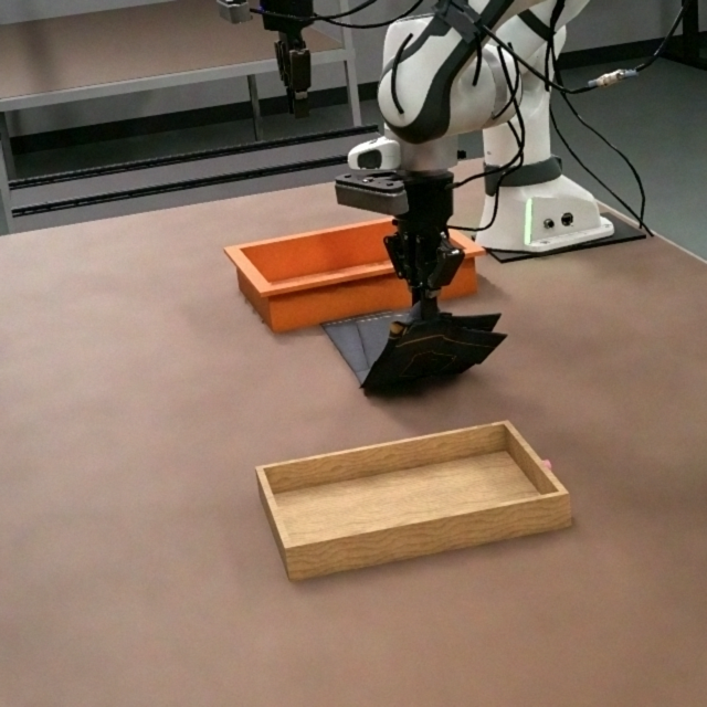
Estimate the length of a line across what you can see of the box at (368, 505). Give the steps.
Actual size ≈ 31.1 cm
Endpoints: (269, 524), (551, 470)
Apparent size = √((551 − 269)² + (524 − 470)²) = 287 px
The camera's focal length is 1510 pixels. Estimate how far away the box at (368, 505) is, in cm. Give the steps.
Depth = focal length × actual size ÷ apparent size = 1510 × 31.1 ÷ 287 = 163.6 cm
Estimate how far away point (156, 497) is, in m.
1.778
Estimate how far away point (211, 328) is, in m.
2.349
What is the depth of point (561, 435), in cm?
181.6
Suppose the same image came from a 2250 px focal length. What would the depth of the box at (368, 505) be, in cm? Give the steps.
Depth = focal length × actual size ÷ apparent size = 2250 × 31.1 ÷ 287 = 243.8 cm
